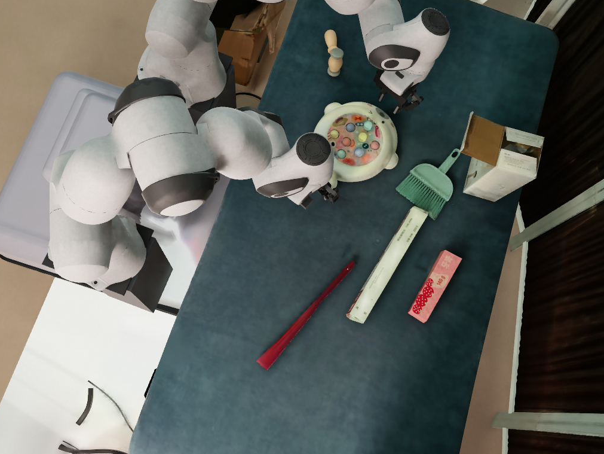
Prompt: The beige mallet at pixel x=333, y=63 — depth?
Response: 1.73 meters

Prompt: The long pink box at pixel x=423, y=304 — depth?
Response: 1.61 meters

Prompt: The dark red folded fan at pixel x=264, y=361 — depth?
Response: 1.56 meters

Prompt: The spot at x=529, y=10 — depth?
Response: 2.57 meters

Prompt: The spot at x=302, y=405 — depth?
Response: 1.56 meters

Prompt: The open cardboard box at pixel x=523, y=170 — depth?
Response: 1.59 meters

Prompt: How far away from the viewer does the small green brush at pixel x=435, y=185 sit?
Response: 1.71 meters

